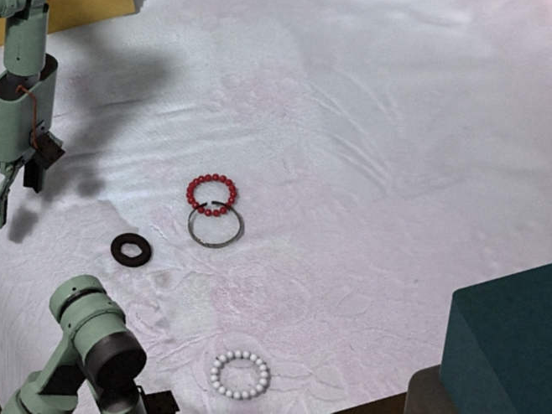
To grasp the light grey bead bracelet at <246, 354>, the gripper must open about 0.06 metres.
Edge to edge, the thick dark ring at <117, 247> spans 0.05 metres.
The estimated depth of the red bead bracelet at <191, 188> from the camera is 3.44 metres.
